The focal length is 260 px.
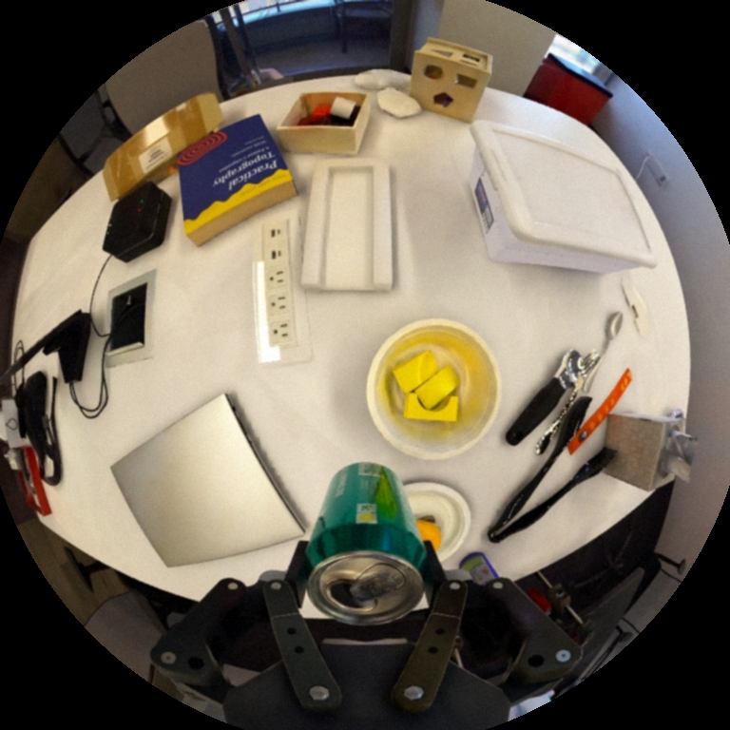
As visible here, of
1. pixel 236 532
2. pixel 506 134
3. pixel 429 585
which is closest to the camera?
pixel 429 585

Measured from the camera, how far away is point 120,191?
29.9cm

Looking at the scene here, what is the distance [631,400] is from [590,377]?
0.157 m

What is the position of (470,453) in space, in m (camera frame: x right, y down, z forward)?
(0.145, 0.122, 0.330)

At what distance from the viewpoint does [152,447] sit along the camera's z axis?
31.2cm

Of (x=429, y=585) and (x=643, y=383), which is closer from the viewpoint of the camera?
(x=429, y=585)

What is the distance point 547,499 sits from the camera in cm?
31.5

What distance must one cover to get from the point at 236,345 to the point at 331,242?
19.2 centimetres

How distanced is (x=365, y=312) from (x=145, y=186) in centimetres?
47.1

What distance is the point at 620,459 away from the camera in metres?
0.277

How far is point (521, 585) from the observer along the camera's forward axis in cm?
102.5

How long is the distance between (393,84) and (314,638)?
2.489 meters

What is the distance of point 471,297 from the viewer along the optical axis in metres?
0.338

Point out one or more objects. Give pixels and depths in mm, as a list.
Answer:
- green soda can (353,567): 93 mm
- white bowl (451,347): 315 mm
- white tray (351,230): 332 mm
- laptop (188,488): 309 mm

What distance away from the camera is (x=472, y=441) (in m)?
0.270

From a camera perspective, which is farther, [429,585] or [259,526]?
[259,526]

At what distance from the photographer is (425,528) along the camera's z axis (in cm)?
29.4

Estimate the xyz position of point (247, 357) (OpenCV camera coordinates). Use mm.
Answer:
(-160, -10, 337)
